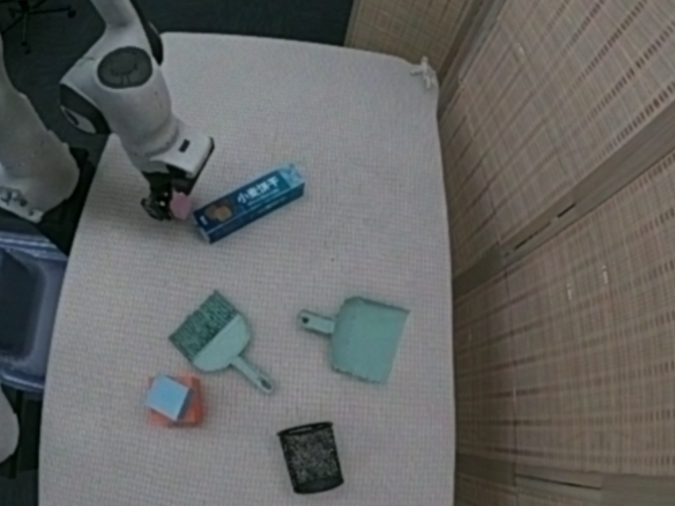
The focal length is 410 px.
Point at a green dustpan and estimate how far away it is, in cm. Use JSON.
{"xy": [359, 324], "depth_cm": 70.3}
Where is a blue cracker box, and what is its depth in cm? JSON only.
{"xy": [240, 201], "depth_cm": 70.6}
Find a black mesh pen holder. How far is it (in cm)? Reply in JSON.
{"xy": [301, 489], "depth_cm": 51.8}
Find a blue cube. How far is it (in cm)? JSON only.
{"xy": [166, 393], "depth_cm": 49.1}
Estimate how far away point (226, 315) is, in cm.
66.3
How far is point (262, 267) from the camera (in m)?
0.711
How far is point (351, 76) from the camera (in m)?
0.937
